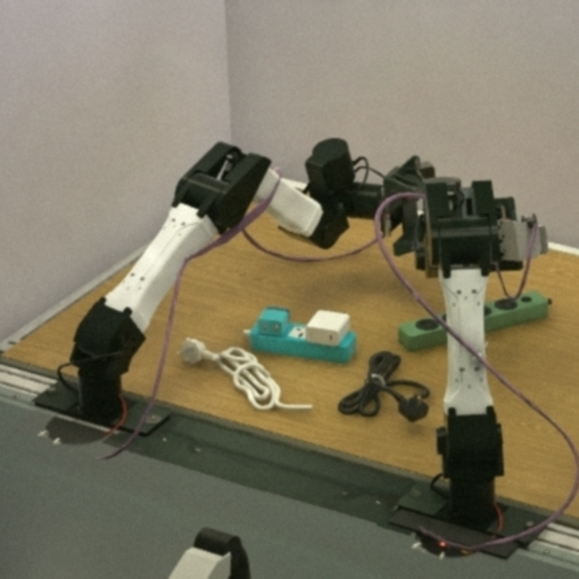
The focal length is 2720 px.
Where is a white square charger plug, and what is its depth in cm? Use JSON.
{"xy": [326, 327], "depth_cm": 404.4}
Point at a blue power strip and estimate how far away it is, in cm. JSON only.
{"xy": [262, 342], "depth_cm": 409.2}
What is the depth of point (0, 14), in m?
4.02
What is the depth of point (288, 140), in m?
4.61
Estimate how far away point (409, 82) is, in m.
4.44
